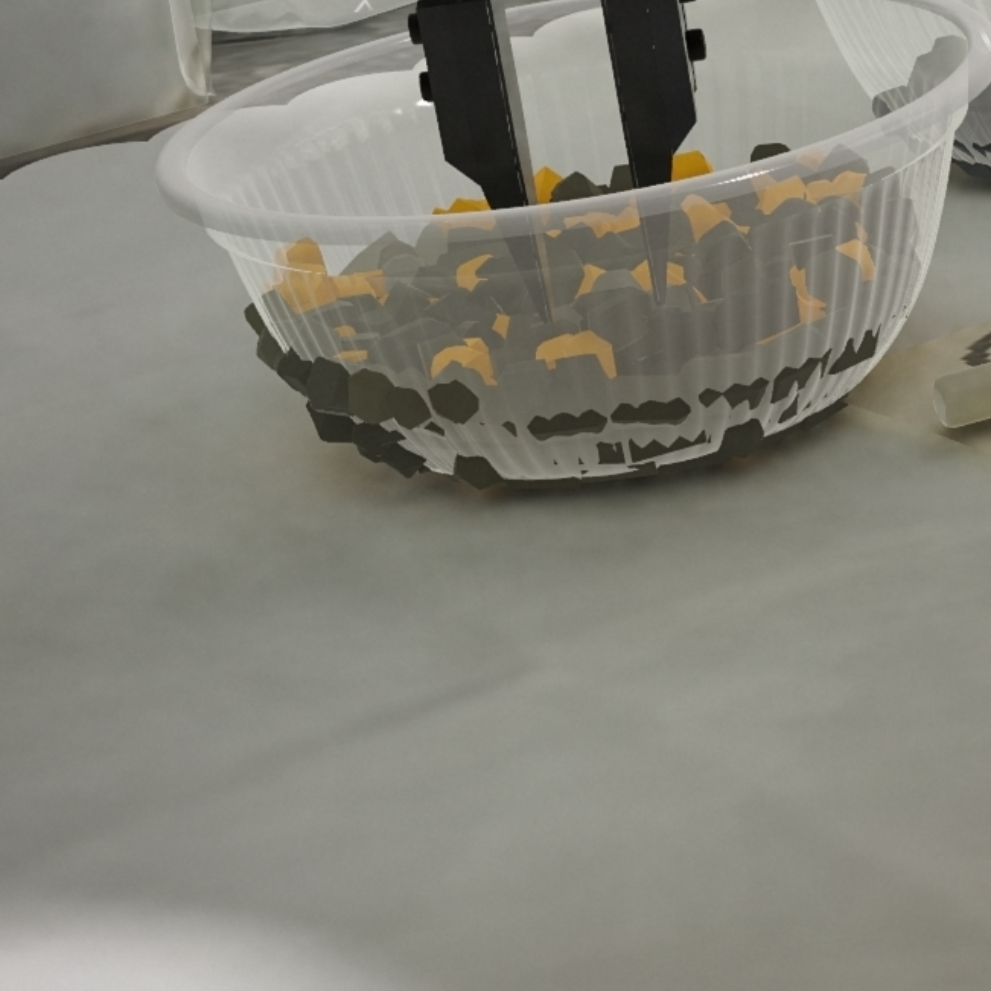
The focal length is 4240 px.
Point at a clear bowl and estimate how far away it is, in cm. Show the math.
Pixel: (395, 303)
Opposite edges: (251, 297), (948, 180)
Size in pixels = √((948 − 251)² + (297 − 180)²) = 707 px
True size ≈ 11.8 cm
Depth = focal length × true size / size in pixels = 4240 × 11.8 / 707 = 70.8 cm
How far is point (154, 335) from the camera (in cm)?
83.4
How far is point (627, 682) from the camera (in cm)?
62.6
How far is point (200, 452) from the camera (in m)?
0.760
